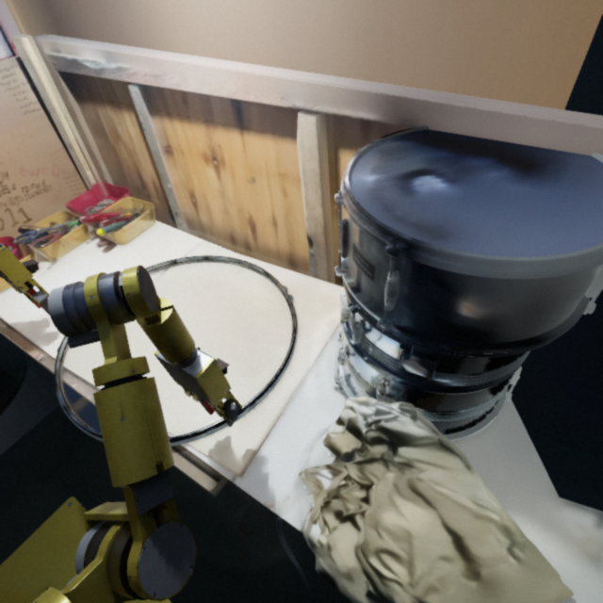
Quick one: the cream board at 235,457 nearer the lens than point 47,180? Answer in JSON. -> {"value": true}
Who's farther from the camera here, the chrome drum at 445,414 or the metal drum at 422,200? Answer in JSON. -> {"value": "chrome drum"}
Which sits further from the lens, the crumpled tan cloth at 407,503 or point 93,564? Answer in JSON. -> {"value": "crumpled tan cloth at 407,503"}
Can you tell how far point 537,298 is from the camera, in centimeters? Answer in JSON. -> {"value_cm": 46.2}
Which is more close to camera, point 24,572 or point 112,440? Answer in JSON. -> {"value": "point 112,440"}
